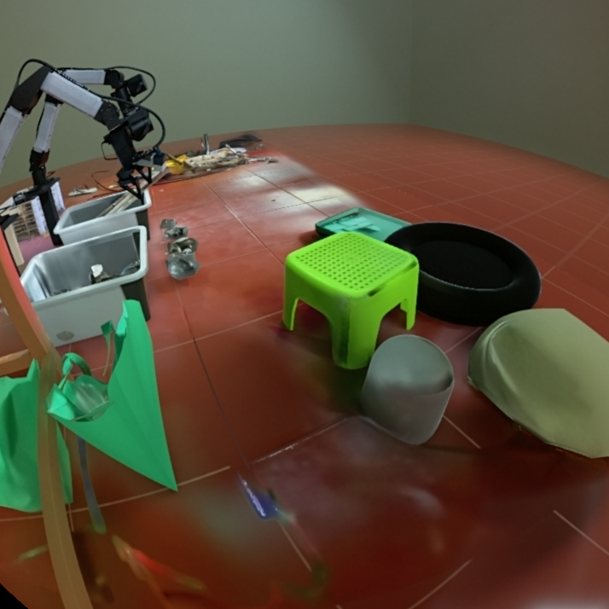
What's the distance to the green plastic stool at <316, 271> from the camera position?
22.2 in
Depth to the grey tapered cylinder at <413, 415>, please.
16.6 in
Relative to the camera, is point <46, 159> nearer than the open green shopping bag at <85, 410>?
no
